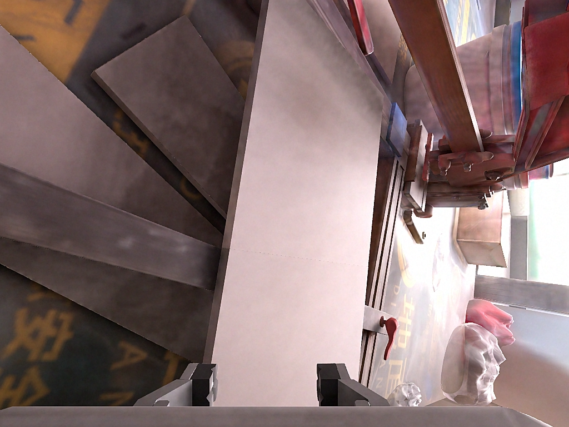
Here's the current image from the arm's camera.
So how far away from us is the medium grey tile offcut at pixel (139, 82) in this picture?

0.219 m.

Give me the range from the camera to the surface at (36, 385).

Approximately 0.183 m.

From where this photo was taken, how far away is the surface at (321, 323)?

The camera is 0.297 m from the surface at (321, 323).

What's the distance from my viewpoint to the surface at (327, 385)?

It's 0.138 m away.

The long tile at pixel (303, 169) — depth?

About 0.273 m from the camera.

